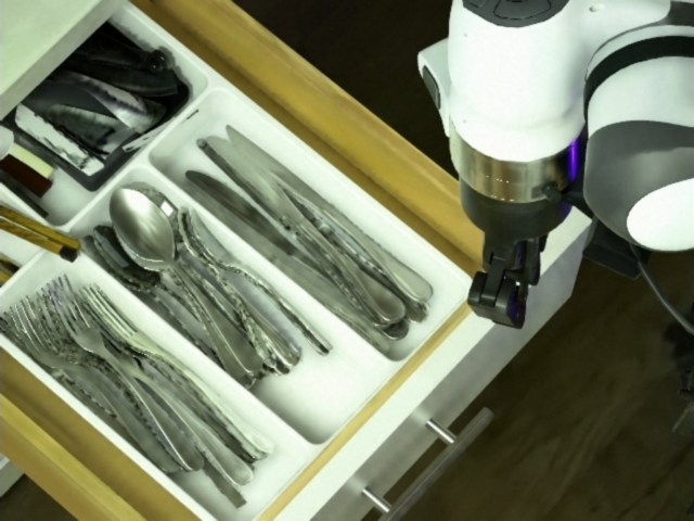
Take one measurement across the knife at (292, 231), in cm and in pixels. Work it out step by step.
Real size ≈ 22.2 cm
Endpoints: (201, 139), (386, 327)
Size in pixels = √((386 - 201)² + (327 - 139)²) = 264 px
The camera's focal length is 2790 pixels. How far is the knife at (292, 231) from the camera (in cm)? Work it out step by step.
Depth = focal length · real size / size in pixels = 2790 · 22.2 / 264 = 234.6 cm
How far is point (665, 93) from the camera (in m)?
1.618
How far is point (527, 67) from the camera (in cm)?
164.0
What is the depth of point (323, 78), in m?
2.217
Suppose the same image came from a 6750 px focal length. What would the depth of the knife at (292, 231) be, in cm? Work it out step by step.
Depth = focal length · real size / size in pixels = 6750 · 22.2 / 264 = 567.6 cm
